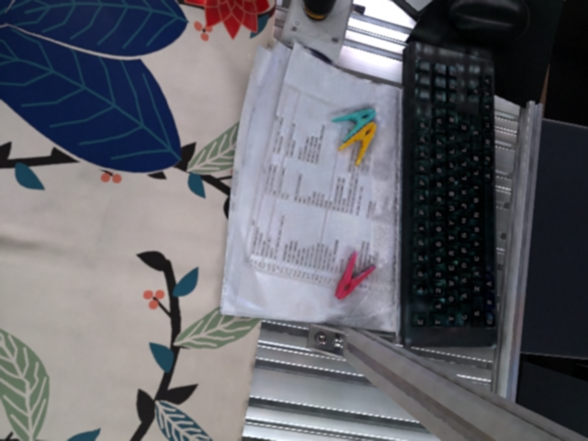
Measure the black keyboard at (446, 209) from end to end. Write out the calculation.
Actual size ≈ 36.5 cm
Endpoints: (446, 49), (446, 347)
Size in pixels = 347 - 49 = 298 px
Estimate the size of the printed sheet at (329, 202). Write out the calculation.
Actual size ≈ 29.1 cm
Endpoints: (315, 319), (346, 72)
Size in pixels = √((346 - 315)² + (319 - 72)²) = 249 px
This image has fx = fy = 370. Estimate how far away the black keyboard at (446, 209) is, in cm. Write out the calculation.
Distance from the camera = focal length × actual size / size in pixels = 370 × 36.5 / 298 = 45.3 cm
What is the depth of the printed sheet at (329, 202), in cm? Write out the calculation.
Distance from the camera = focal length × actual size / size in pixels = 370 × 29.1 / 249 = 43.2 cm
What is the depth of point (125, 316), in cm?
38.6
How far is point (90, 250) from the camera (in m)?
0.386
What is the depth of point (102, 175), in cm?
39.8
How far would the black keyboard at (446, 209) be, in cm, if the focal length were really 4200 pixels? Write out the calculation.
Distance from the camera = focal length × actual size / size in pixels = 4200 × 36.5 / 298 = 514.4 cm
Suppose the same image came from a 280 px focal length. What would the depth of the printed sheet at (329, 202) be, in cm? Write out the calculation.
Distance from the camera = focal length × actual size / size in pixels = 280 × 29.1 / 249 = 32.7 cm
